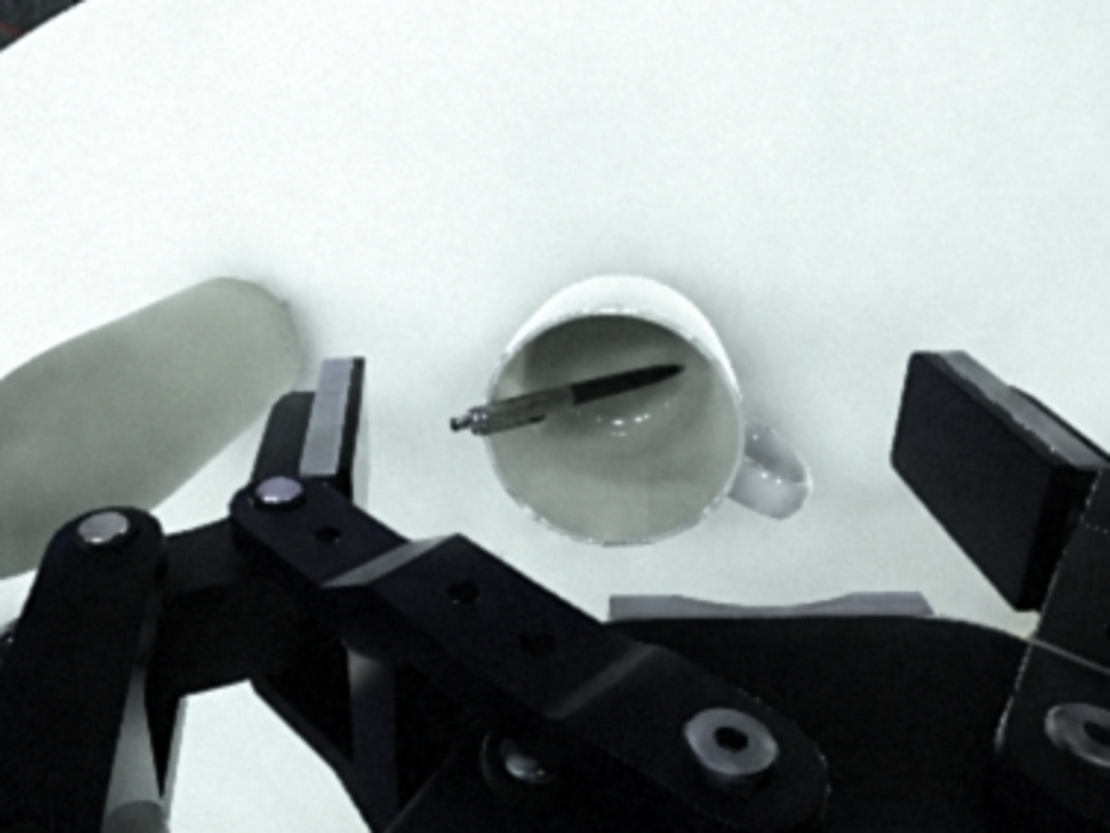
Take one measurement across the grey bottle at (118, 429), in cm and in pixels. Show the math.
True span ≈ 6.6 cm
Opposite edges: (65, 341), (162, 503)
Span in pixels = √((162 - 65)² + (503 - 341)²) = 189 px
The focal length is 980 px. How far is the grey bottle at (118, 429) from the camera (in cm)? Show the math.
Depth = focal length × true span / span in pixels = 980 × 6.6 / 189 = 34.2 cm
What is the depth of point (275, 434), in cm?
13.3
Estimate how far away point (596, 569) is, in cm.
46.8
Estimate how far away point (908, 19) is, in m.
0.381
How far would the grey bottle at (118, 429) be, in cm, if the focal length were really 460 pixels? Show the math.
Depth = focal length × true span / span in pixels = 460 × 6.6 / 189 = 16.1 cm
